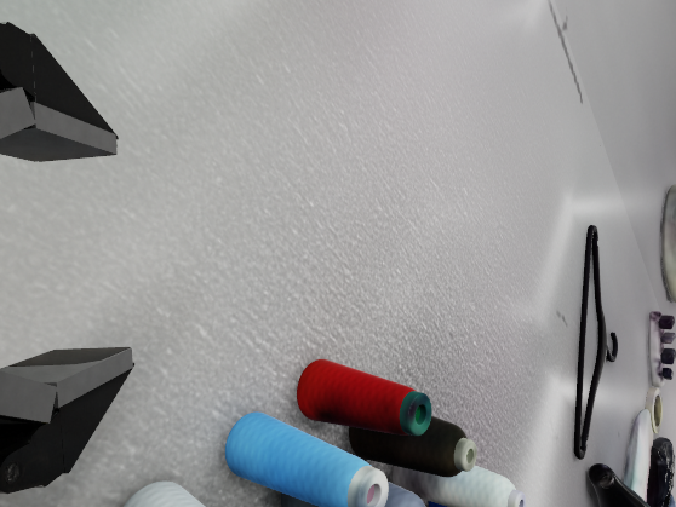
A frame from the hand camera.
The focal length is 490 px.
the black plastic clothes hanger at pixel 591,235 depth: 89.4 centimeters.
the spot at 236,435 camera depth: 33.5 centimeters.
the spot at 653,165 camera range: 128.0 centimeters.
the spot at 436,479 observed depth: 44.5 centimeters.
